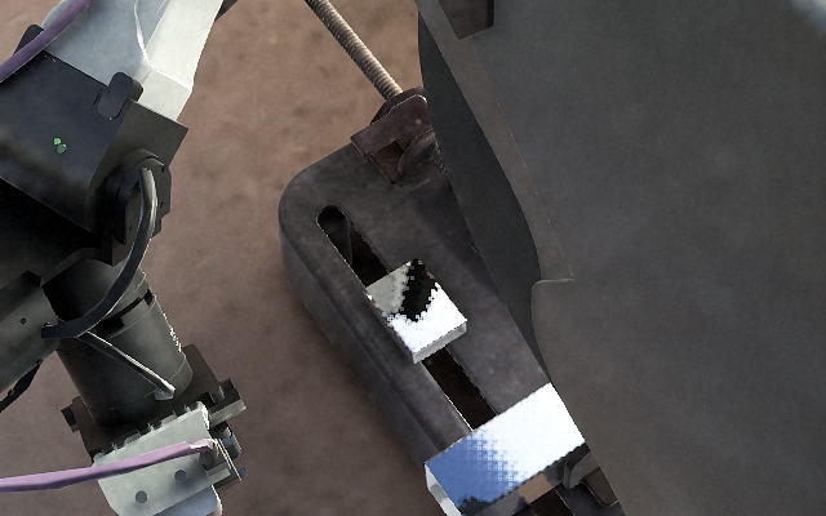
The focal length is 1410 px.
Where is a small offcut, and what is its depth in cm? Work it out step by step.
Location: (413, 301)
Edges: (389, 273), (442, 346)
Size in pixels = √((442 − 389)² + (346 − 273)²) = 90 px
Physical size ≈ 5.2 cm
Distance from the camera = focal length × physical size / size in pixels = 1410 × 5.2 / 90 = 81.5 cm
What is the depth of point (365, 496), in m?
0.830
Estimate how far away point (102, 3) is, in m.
0.635
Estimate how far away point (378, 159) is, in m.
0.855
